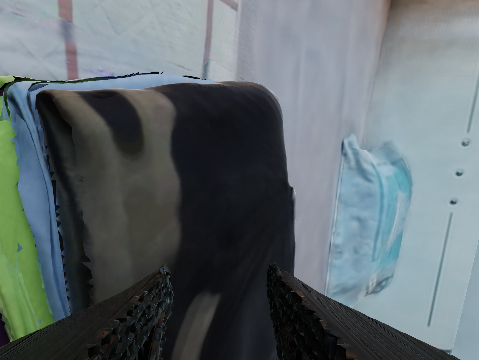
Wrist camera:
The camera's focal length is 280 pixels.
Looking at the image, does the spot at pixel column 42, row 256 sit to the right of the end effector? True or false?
false

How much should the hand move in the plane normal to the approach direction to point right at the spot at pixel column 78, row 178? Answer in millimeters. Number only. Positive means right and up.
(-63, 37)

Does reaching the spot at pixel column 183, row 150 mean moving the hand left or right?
left

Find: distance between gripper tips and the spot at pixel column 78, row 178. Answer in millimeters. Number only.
76

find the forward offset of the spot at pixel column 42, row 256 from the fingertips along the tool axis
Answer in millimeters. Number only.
31

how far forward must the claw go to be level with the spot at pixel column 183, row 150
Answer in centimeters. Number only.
5.8

